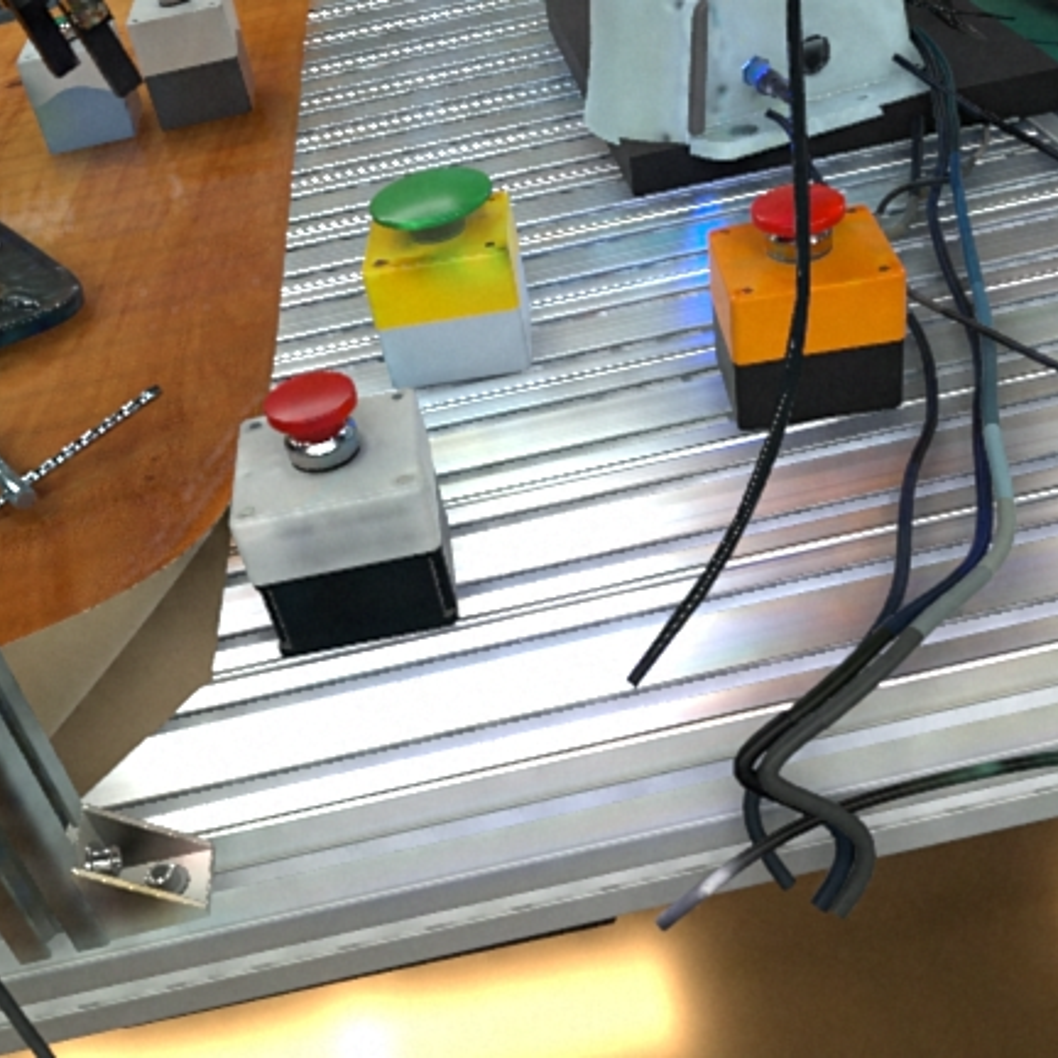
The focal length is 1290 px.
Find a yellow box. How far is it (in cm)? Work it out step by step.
Pixel: (456, 300)
Edge pixels: (424, 172), (462, 379)
Apparent size = √((462 - 424)² + (379 - 172)²) = 210 px
True size ≈ 10.2 cm
Distance = focal length · true size / apparent size = 1290 · 10.2 / 210 = 62.7 cm
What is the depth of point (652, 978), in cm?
119.6
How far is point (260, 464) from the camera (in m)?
0.490
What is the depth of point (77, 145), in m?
1.002
